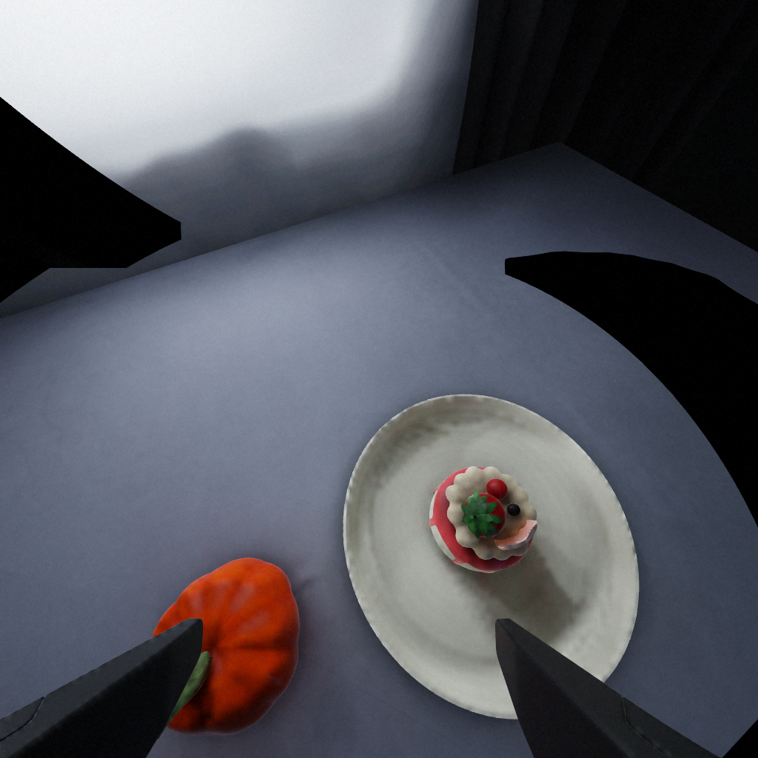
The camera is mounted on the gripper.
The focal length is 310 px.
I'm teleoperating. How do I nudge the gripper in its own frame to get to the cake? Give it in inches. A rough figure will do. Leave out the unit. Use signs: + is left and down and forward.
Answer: [-2, 0, 3]
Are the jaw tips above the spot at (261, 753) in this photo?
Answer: Yep.
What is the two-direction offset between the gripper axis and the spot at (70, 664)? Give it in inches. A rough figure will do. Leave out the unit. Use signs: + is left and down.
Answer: [7, 4]
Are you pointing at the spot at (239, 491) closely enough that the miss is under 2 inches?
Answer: Nope.
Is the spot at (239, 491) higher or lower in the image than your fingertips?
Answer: Higher.
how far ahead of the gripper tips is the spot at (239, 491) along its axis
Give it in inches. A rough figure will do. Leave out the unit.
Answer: 6
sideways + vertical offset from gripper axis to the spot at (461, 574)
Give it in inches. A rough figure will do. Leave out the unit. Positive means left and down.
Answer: [-3, 2]
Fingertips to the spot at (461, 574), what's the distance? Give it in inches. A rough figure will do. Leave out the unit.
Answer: 6
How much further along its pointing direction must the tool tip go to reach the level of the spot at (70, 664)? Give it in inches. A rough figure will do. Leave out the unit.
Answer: 5
